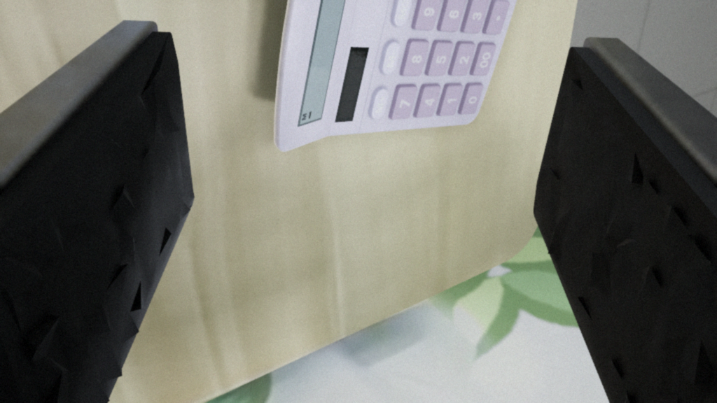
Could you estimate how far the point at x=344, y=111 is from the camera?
Around 274 mm.
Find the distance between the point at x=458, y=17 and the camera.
It's roughly 288 mm from the lens.
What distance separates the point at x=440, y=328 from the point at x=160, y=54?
approx 396 mm
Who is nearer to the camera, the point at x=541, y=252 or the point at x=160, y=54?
The point at x=160, y=54.
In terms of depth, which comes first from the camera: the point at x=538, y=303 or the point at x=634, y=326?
The point at x=634, y=326, it seems.
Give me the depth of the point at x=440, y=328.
Depth: 441 mm.
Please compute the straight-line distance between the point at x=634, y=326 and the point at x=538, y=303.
420 mm or so.
